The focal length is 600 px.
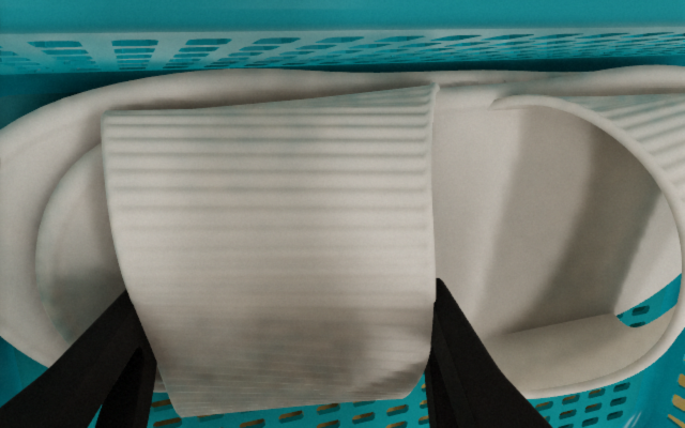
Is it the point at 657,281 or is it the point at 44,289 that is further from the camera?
the point at 657,281

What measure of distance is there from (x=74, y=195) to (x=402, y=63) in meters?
0.10

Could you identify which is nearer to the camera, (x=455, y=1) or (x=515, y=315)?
(x=455, y=1)

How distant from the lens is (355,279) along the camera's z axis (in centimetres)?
12.0

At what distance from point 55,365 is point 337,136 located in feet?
0.23

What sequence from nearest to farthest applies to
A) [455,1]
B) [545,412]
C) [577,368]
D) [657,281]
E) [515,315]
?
1. [455,1]
2. [577,368]
3. [515,315]
4. [657,281]
5. [545,412]

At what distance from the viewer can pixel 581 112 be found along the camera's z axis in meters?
0.14

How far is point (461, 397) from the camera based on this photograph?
0.10 metres

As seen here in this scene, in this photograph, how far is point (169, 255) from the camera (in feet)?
0.38

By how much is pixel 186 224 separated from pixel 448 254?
0.291 feet

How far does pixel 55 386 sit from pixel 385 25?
78 mm

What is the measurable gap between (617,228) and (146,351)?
0.15m

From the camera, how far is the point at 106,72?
0.16 m

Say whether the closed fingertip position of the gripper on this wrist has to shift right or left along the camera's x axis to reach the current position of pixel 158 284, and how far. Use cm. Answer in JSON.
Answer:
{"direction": "left", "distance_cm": 2.4}

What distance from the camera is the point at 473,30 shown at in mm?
89

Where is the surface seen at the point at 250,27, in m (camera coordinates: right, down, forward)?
(-0.011, -0.023, 0.073)

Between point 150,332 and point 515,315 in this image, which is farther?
point 515,315

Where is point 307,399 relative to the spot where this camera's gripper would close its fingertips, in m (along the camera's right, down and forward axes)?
(0.003, 0.029, 0.016)

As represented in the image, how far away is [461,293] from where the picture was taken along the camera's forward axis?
18.9 centimetres

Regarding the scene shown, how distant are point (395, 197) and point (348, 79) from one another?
43 millimetres

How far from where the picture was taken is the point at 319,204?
0.12 metres

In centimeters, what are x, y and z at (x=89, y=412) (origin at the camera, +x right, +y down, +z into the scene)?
(-4.4, 3.4, 10.3)

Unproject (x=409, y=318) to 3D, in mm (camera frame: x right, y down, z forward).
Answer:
(14, 22, 124)

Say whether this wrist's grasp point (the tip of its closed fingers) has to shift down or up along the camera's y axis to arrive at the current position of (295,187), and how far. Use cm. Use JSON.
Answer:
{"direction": "up", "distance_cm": 2.4}

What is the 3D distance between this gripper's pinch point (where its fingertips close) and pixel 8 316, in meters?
0.07

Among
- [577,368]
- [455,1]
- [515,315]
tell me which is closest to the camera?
[455,1]

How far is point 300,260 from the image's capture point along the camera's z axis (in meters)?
0.12
